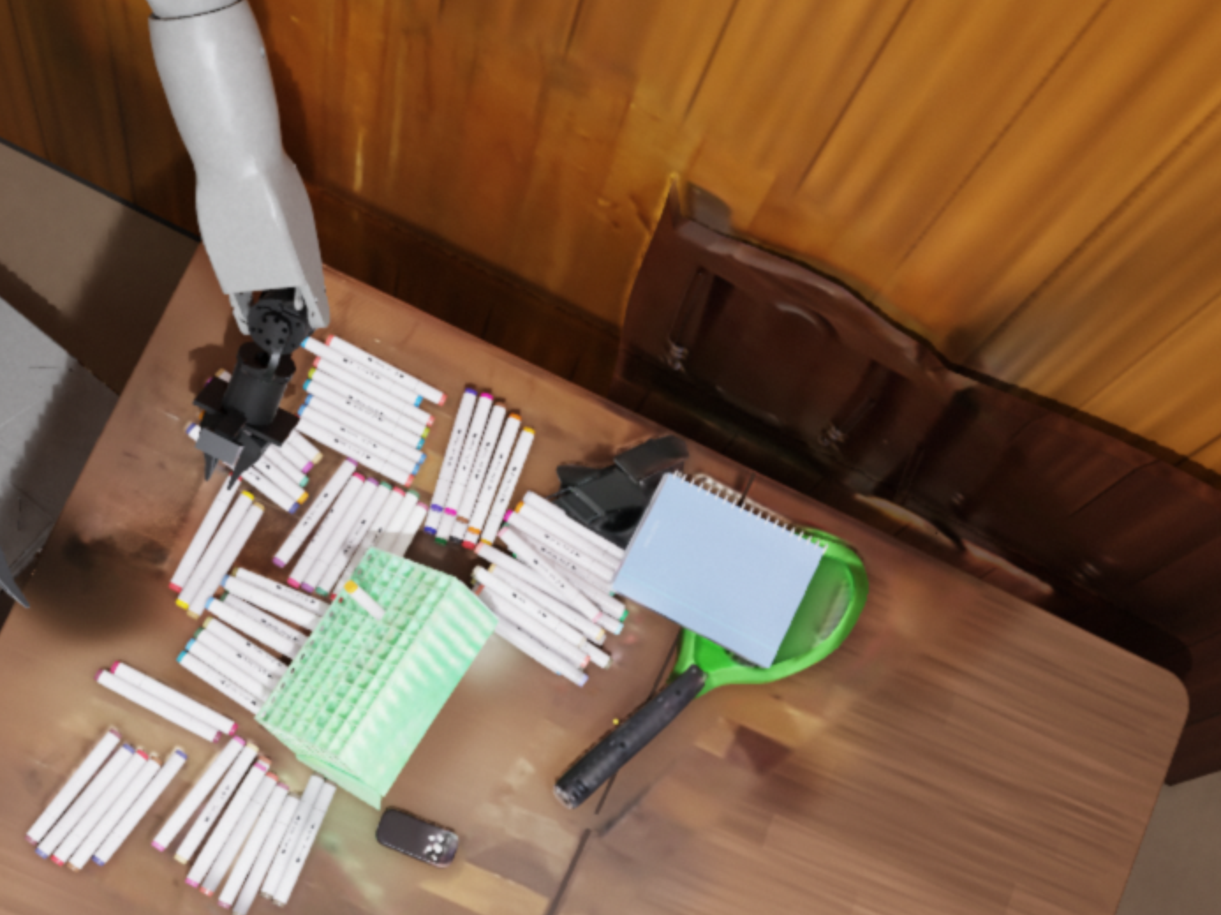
Relative to the camera, the blue spiral notebook sits at a depth of 7.9 feet.
For the blue spiral notebook, the width is 0.7 feet.
